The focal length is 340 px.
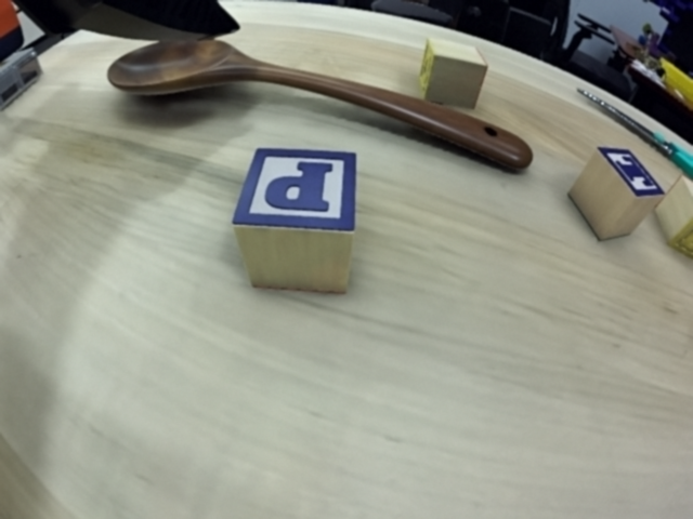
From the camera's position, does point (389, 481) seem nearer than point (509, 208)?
Yes

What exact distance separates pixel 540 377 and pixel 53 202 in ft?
0.683

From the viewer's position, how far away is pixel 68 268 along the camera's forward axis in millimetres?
100

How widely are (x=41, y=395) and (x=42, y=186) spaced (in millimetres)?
111

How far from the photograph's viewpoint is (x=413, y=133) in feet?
0.507

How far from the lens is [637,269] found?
0.118 meters

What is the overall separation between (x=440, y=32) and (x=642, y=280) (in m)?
0.264

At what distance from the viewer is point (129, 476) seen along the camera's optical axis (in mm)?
67

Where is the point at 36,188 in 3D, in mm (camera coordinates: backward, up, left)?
(-124, 36, 159)

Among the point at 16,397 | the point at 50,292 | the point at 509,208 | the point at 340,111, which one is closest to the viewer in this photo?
the point at 16,397

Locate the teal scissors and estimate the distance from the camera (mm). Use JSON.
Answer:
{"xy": [678, 158], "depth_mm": 180}

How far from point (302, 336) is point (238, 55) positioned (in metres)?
0.152

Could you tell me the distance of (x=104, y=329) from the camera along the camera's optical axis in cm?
9.0

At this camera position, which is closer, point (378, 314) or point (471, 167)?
point (378, 314)

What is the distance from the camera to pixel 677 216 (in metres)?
0.123

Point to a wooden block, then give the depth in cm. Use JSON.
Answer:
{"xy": [310, 200], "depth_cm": 8.3}

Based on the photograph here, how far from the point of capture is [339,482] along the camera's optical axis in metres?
0.073

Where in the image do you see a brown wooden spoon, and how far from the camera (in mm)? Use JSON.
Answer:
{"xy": [149, 75], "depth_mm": 170}

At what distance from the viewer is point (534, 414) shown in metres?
0.084

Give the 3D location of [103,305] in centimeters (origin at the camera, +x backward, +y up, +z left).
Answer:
(-9.4, -1.5, 8.1)
